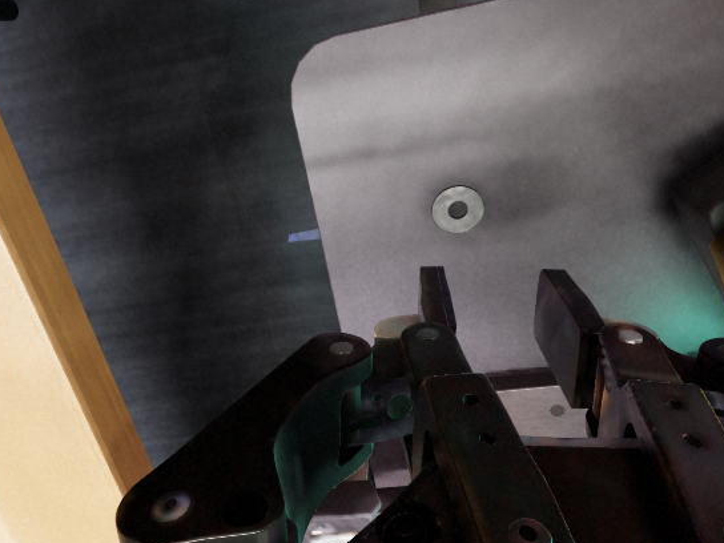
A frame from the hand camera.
Give the depth of the washer relative to the camera. In inches, please. No need to be exact. -> 8 inches
How far do the fingertips need to slide left or right to match up with the point at [541, 43]? In inches, please. No need to be exact. -> right: 1 inch
how far forward must the claw go to be level with the point at [541, 43]
In inches, please. No need to be exact. -> 2 inches
